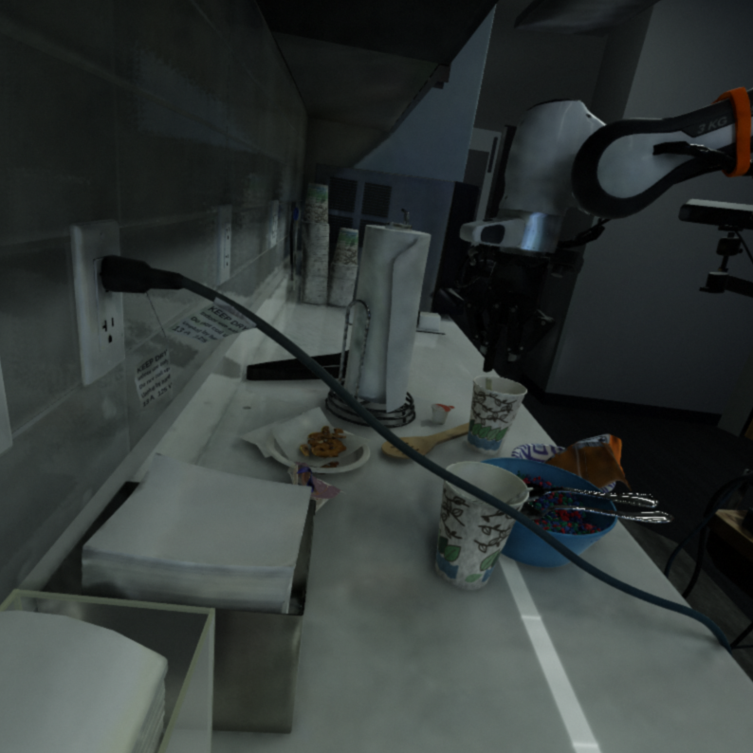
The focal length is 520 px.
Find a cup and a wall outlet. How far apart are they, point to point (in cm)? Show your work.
Cup: pixel (493, 412), depth ≈ 82.2 cm
Wall outlet: pixel (99, 351), depth ≈ 39.6 cm
Difference across the image ≈ 40.2 cm
Depth difference = 82.2 − 39.6 = 42.6 cm
Total distance = √(difference across the image² + depth difference²) = √(40.2² + 42.6²) = 58.6 cm
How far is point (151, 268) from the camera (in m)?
0.39
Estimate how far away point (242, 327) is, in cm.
41.9
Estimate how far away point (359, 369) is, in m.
0.86
